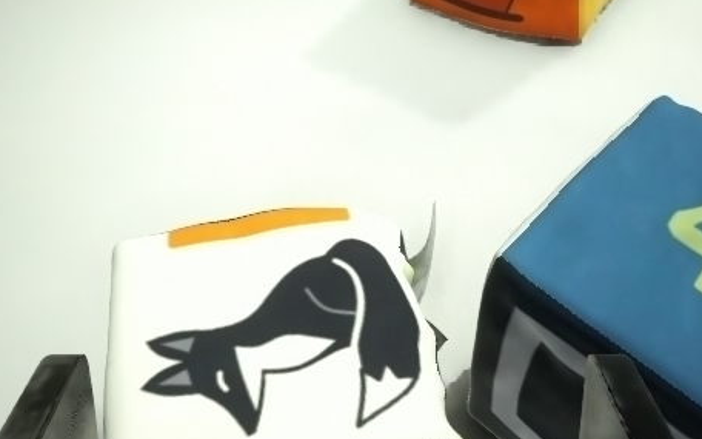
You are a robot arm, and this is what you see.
The spot at pixel (x=325, y=0) sits 43.5 centimeters from the camera.
The spot at pixel (x=342, y=193) sits 36.0 centimeters from the camera.
The spot at pixel (x=454, y=415) sits 29.9 centimeters from the camera.
The spot at pixel (x=627, y=42) sits 40.8 centimeters from the camera.
The spot at pixel (x=653, y=248) sits 23.6 centimeters from the camera.
The spot at pixel (x=397, y=0) sits 43.3 centimeters from the camera.
The estimated depth of the spot at pixel (x=211, y=25) from the camera is 42.8 centimeters.
The segment joining the spot at pixel (x=627, y=42) and the spot at pixel (x=342, y=193) has a length of 14.4 centimeters.
